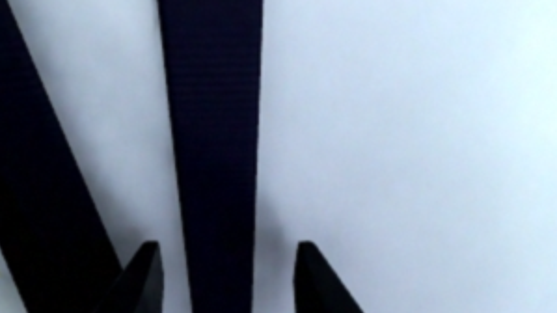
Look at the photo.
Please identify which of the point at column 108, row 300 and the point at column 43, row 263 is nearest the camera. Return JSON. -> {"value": "point at column 108, row 300"}
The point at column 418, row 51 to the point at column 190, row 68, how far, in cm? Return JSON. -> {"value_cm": 3.9}
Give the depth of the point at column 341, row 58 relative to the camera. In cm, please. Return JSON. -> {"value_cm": 8.0}
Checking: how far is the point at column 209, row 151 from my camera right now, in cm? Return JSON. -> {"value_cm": 8.7}
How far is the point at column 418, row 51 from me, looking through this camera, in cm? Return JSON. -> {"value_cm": 8.0}
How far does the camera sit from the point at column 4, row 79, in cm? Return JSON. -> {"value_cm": 7.1}
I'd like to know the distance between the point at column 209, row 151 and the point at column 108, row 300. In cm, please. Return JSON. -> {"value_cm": 3.2}
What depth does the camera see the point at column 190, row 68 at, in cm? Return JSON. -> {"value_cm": 7.5}
